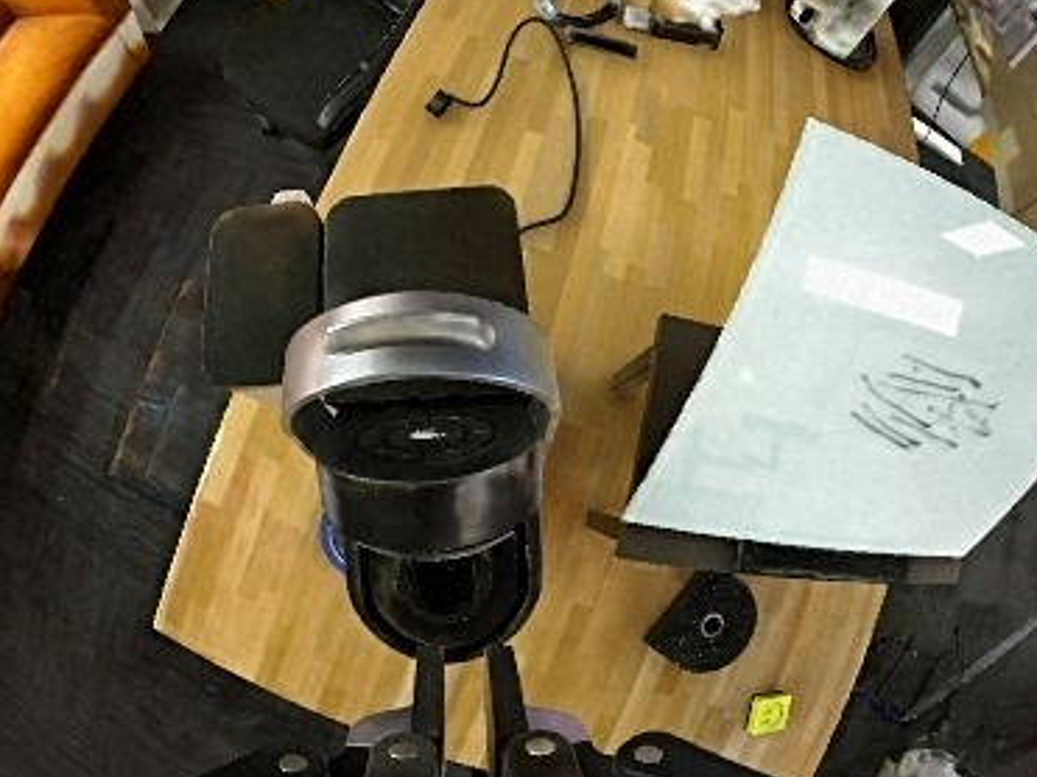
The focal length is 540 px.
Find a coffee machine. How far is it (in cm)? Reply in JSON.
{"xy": [468, 568], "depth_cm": 34.2}
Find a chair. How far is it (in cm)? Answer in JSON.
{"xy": [289, 51], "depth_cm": 110.1}
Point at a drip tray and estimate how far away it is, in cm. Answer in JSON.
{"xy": [697, 579], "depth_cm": 51.3}
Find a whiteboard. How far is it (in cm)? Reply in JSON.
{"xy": [828, 431], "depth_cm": 28.7}
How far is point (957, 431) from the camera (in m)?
0.262
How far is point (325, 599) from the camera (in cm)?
54.9
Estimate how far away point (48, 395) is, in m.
1.392
